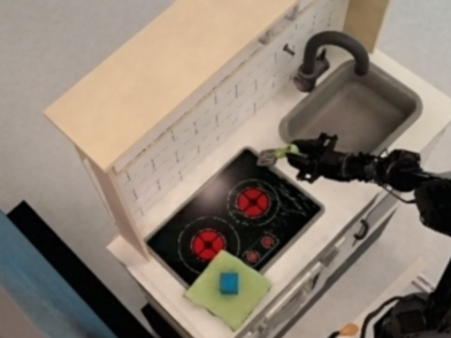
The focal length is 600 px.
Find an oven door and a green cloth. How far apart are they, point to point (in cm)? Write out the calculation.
Oven door: at (276, 322), depth: about 115.3 cm
Green cloth: at (231, 308), depth: about 101.0 cm
Offset across the image: about 11.3 cm
Depth offset = 115.3 - 101.0 = 14.3 cm
Distance = sqrt(offset across the image^2 + depth offset^2) = sqrt(11.3^2 + 14.3^2) = 18.2 cm
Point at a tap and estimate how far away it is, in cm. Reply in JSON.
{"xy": [307, 79], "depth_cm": 113.2}
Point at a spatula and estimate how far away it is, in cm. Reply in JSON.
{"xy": [293, 148], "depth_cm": 102.2}
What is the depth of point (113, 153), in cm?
67.2
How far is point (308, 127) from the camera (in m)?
1.22
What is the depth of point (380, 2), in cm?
107.4
